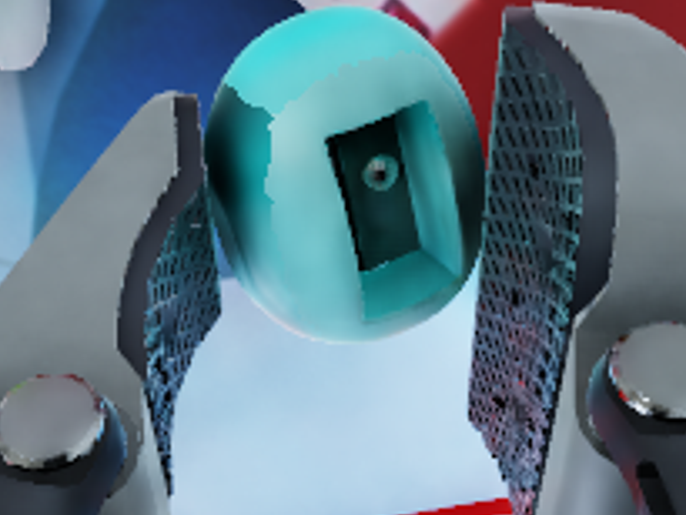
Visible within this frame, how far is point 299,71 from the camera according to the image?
0.369ft

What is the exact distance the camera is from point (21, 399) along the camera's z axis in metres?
0.09

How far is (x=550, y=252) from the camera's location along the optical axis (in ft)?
0.34

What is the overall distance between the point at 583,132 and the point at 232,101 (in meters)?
0.04

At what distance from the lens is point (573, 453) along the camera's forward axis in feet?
0.28

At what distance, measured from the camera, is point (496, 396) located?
5.14 inches

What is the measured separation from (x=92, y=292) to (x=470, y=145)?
41 mm

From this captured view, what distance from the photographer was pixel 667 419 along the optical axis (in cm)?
7.8

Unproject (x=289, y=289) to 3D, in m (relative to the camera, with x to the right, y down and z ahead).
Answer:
(-0.005, 0.003, 0.119)

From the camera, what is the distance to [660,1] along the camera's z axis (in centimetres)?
25.3

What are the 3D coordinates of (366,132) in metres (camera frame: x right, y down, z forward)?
(0.002, -0.013, 0.122)

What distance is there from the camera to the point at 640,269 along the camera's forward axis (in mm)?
86

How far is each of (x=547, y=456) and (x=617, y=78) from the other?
3.4 centimetres
